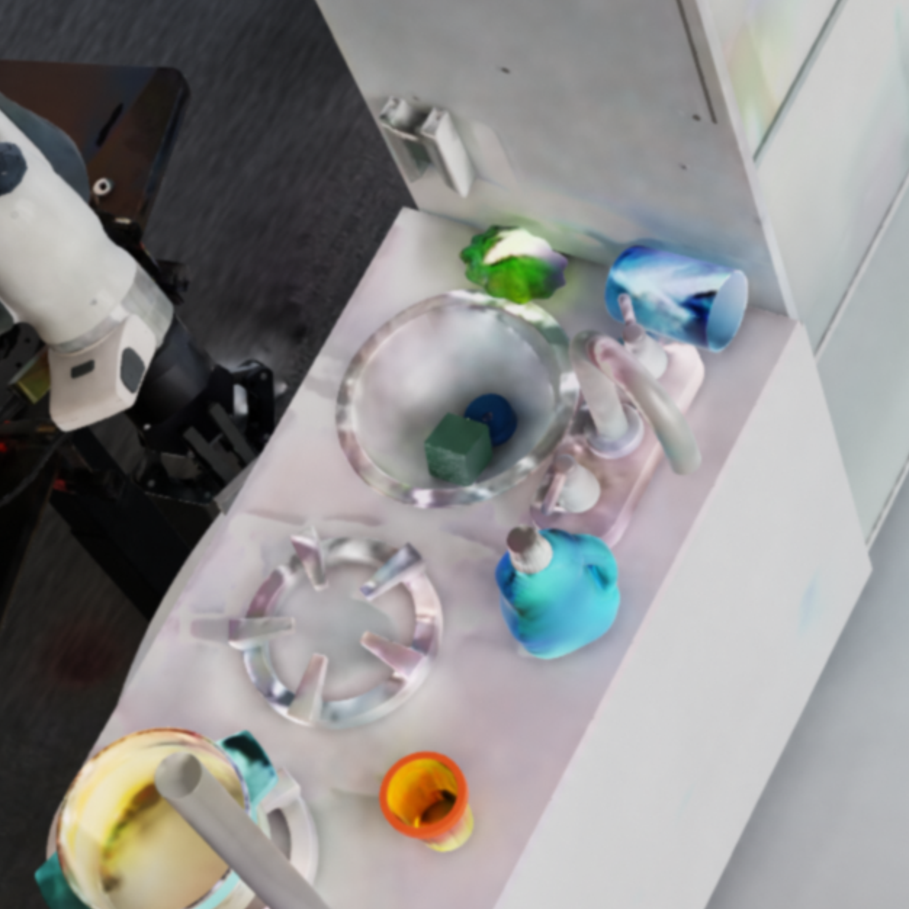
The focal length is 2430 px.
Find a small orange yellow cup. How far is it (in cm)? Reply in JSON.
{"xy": [440, 809], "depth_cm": 149.9}
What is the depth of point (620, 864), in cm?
162.3
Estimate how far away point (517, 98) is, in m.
1.49
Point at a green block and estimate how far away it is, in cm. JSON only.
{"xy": [462, 456], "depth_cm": 163.4}
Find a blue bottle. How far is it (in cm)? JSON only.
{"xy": [568, 617], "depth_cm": 147.2}
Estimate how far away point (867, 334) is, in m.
1.72
